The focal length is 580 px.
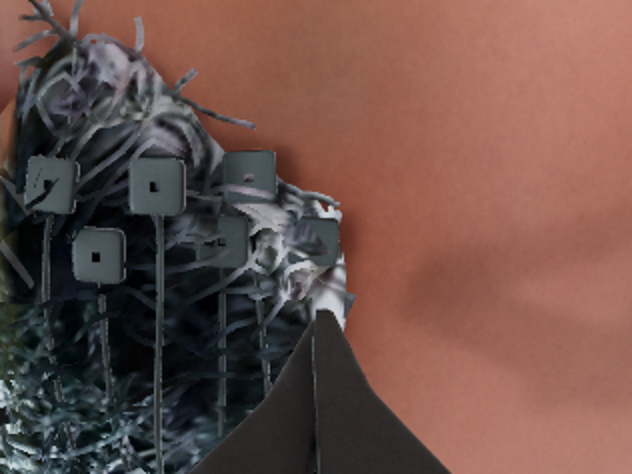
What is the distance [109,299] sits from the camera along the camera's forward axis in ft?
0.39

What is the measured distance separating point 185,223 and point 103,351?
33mm

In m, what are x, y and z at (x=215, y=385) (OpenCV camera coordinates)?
(-0.023, 0.034, 0.128)

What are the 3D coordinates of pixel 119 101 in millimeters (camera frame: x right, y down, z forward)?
(-41, -27, 111)

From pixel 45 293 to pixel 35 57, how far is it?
0.05m

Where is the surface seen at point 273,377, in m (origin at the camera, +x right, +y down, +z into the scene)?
(-0.010, 0.033, 0.133)

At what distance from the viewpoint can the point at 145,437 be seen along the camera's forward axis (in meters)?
0.12

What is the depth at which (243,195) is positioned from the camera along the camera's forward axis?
116mm

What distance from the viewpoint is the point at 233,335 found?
12.7 cm

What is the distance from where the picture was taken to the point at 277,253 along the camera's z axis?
0.404 feet

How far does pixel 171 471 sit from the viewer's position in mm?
131

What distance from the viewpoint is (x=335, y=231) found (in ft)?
0.39

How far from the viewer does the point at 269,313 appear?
129 millimetres

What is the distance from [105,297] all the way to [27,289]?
0.056ft

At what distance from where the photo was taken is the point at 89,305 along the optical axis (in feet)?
0.38
